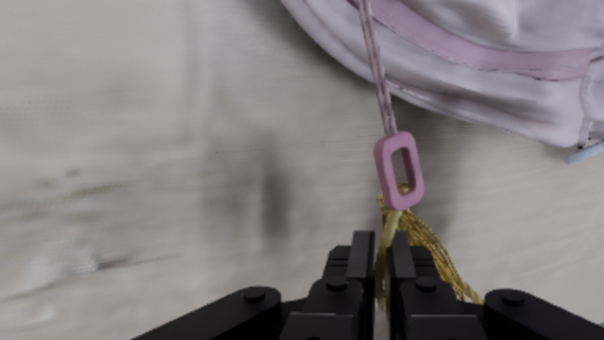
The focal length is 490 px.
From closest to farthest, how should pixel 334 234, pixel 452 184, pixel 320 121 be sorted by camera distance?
pixel 320 121 < pixel 334 234 < pixel 452 184

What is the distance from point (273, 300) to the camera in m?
0.11

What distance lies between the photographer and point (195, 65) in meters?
0.18

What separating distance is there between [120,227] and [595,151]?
251mm

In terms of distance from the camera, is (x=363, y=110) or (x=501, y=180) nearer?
(x=363, y=110)

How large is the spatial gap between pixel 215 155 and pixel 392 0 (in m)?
0.09

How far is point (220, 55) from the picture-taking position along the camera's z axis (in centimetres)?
18.1

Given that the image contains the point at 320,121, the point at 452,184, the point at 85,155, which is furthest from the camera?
the point at 452,184

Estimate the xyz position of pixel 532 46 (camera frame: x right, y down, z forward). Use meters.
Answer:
(0.098, -0.053, 0.196)

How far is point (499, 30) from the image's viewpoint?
16.5cm

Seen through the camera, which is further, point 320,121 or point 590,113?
point 590,113

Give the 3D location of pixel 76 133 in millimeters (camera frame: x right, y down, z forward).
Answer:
(-75, -12, 171)

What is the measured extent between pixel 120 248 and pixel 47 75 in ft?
0.22

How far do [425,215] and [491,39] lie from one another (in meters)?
0.11

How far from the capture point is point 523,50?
0.20 meters

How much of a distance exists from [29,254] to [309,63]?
122 mm

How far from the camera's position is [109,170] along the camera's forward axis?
0.591 feet

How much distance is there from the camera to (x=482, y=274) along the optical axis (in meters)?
0.31

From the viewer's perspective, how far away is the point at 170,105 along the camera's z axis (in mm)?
181

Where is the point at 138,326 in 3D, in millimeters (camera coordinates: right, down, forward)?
(-66, 64, 209)

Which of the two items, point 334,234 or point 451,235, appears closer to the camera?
point 334,234

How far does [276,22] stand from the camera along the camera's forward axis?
0.19 metres

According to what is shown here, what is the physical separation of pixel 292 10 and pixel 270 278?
0.410ft
